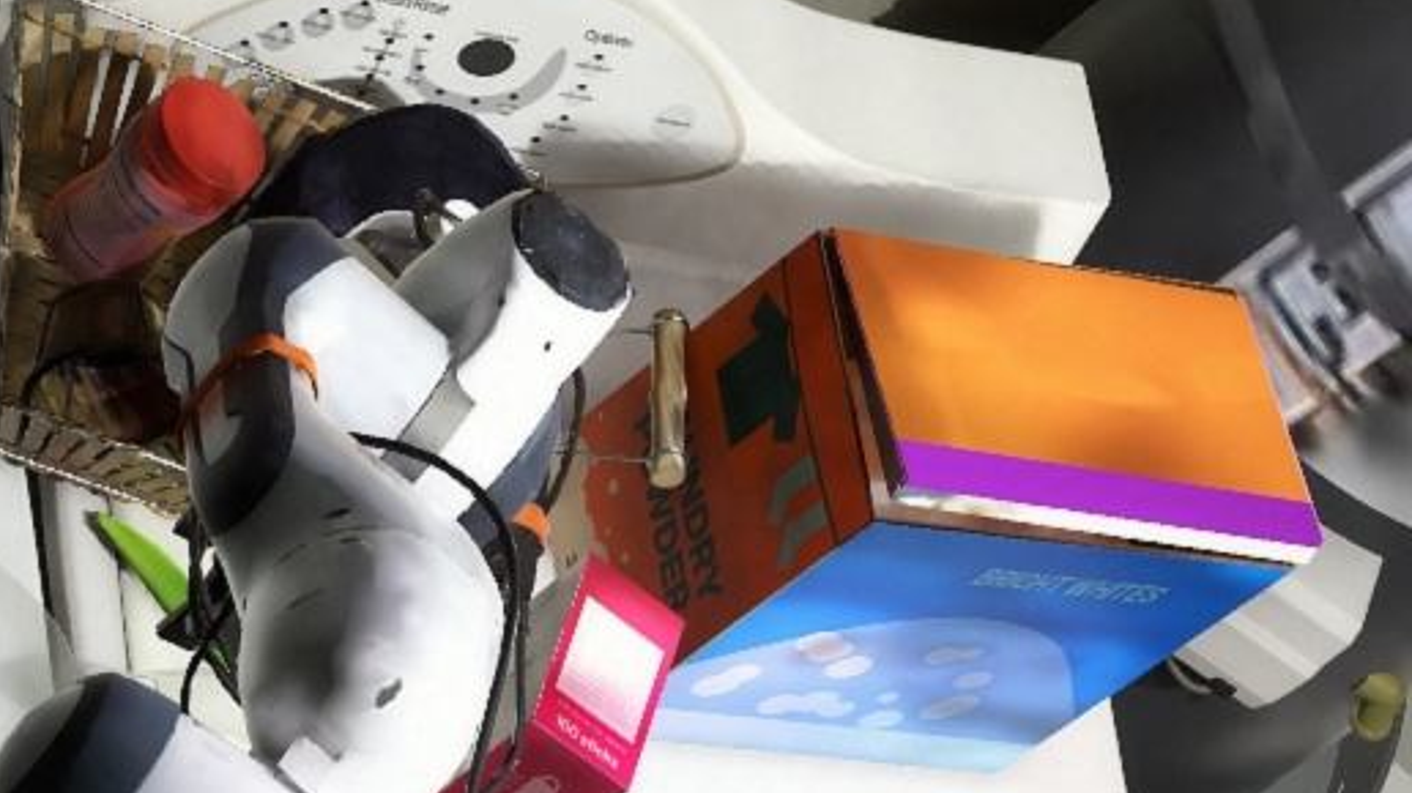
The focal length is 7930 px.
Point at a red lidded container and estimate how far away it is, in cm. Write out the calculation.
Location: (181, 143)
Opposite edges: (68, 275), (240, 104)
Apparent size = sqrt((240 - 68)^2 + (275 - 104)^2) = 243 px
Physical size ≈ 13.2 cm
Distance from the camera = focal length * physical size / apparent size = 7930 * 13.2 / 243 = 430.8 cm
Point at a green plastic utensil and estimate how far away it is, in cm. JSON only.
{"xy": [129, 545], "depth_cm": 406.4}
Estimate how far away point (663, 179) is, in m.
4.339
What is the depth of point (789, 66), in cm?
437.2
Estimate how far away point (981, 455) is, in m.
4.010
